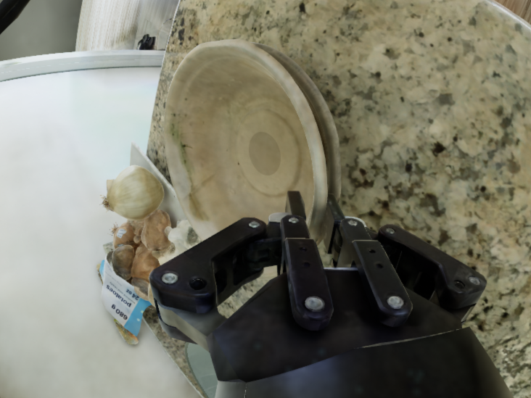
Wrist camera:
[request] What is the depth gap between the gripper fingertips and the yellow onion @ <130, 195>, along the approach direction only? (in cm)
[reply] 18 cm
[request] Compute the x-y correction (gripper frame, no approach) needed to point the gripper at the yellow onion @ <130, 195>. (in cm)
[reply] 24 cm left; 7 cm down
